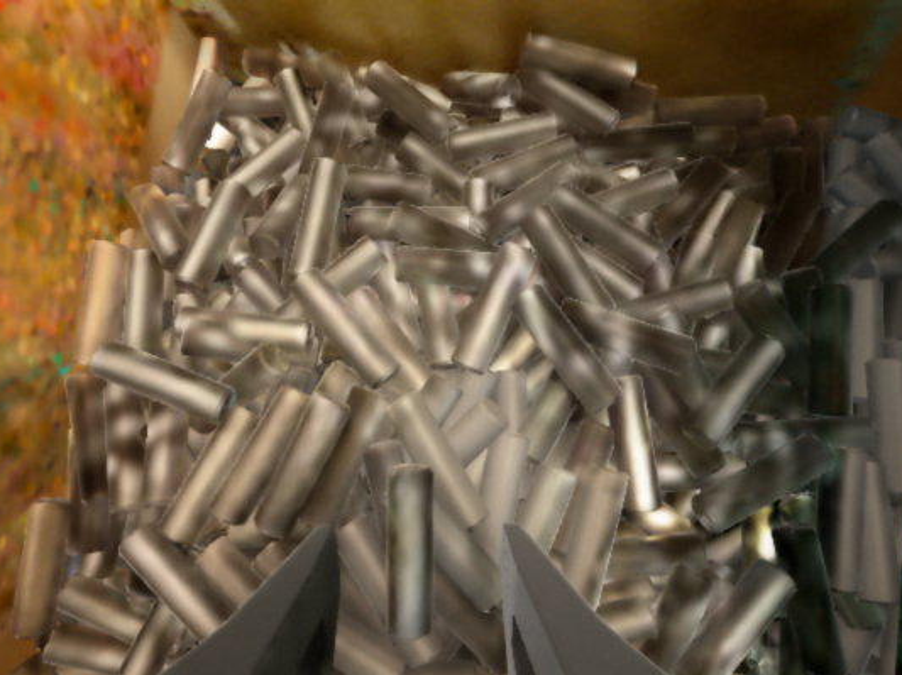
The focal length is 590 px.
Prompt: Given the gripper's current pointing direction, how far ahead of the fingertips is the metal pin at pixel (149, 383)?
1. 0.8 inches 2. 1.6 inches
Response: 2

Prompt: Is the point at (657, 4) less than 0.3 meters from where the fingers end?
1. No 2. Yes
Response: 2

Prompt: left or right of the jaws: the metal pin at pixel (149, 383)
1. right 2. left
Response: 2

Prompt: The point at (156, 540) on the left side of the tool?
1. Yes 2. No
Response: 1

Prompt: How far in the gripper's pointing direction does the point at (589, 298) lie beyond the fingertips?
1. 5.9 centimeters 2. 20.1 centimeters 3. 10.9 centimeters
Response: 1

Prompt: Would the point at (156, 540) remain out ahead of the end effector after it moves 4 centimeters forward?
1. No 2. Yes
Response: 1

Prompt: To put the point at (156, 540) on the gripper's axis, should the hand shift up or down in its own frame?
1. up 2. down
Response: 2

